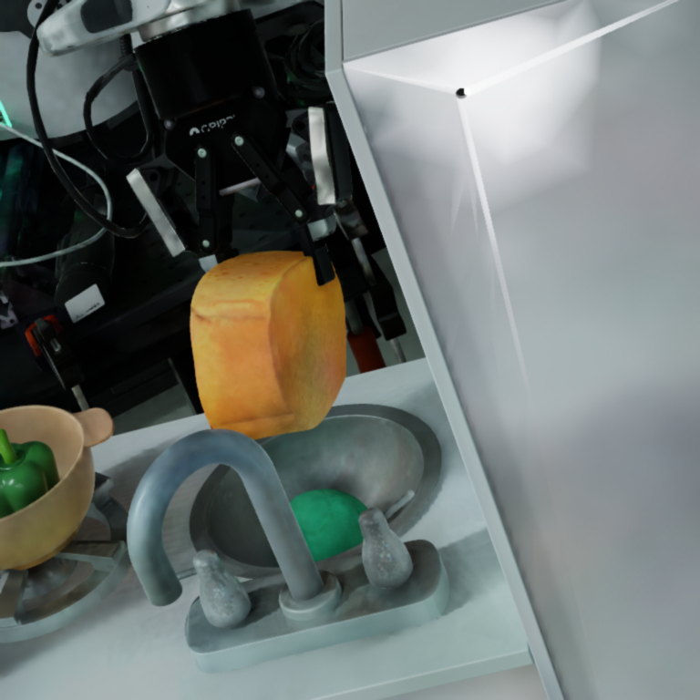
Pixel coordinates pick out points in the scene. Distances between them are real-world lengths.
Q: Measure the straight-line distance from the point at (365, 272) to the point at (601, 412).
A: About 0.76 m.
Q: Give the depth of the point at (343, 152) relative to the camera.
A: About 1.48 m.
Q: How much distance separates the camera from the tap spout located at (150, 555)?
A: About 1.34 m.
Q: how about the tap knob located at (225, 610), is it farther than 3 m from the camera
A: Nope.
